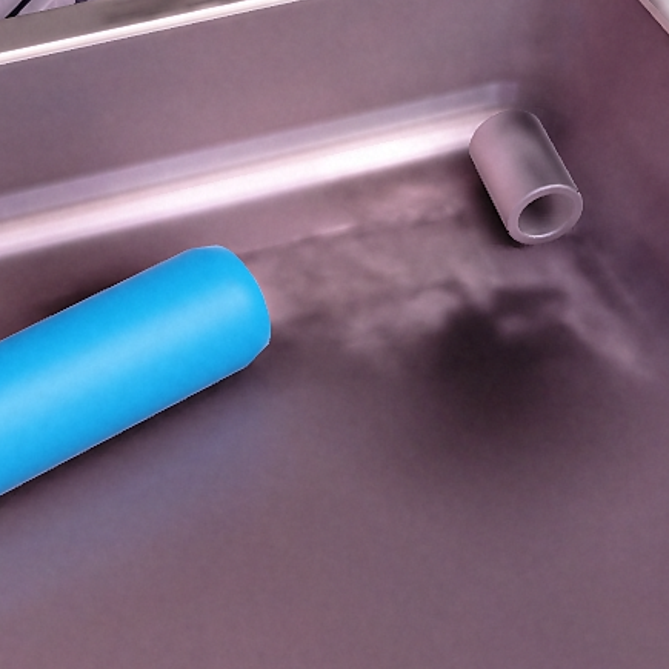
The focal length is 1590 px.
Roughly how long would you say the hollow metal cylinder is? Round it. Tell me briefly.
Probably 3 centimeters.
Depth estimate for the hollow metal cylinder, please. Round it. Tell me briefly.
Somewhere near 32 centimeters.
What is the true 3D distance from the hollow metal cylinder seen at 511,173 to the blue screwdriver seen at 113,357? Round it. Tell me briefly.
Around 10 centimeters.
